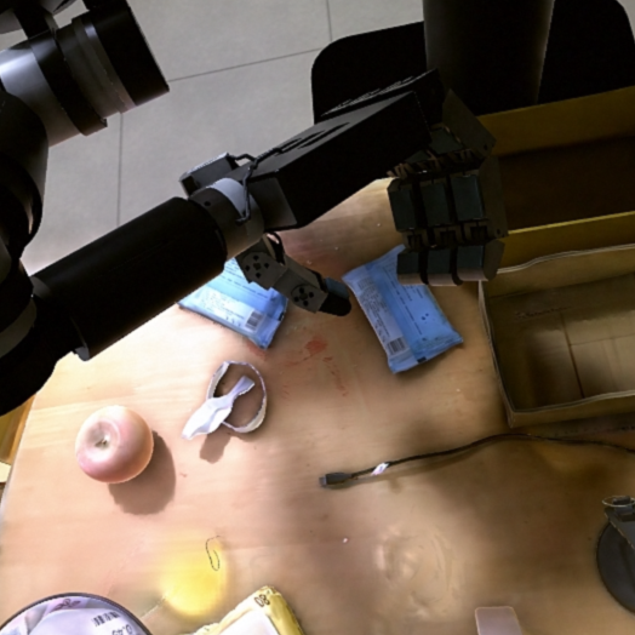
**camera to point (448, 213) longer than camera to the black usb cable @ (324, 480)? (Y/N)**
N.

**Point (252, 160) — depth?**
16.8 inches.

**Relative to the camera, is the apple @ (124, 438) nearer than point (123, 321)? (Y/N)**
N.

